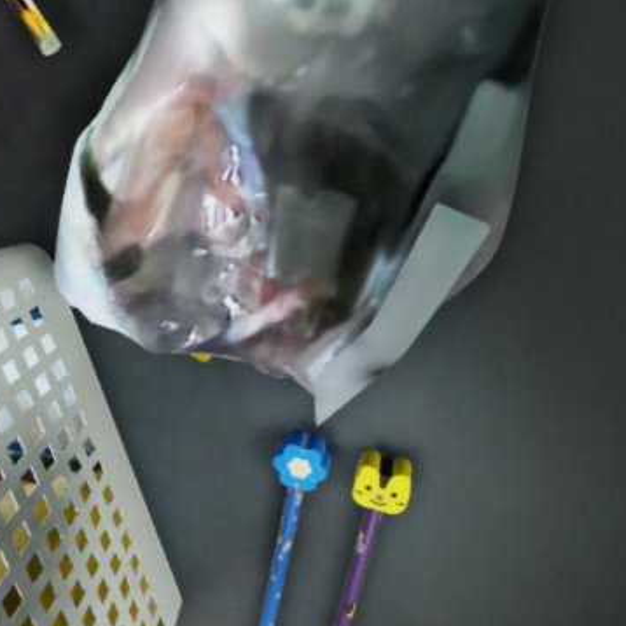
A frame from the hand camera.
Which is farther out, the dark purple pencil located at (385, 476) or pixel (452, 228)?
the dark purple pencil located at (385, 476)
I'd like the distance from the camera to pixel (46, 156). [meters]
0.242 m
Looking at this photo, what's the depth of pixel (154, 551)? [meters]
0.284 m
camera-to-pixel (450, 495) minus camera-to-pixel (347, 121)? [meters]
0.060 m
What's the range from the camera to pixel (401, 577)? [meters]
0.280 m
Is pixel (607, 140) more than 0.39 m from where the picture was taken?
no
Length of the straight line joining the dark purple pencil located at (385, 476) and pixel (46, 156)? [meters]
0.197 m
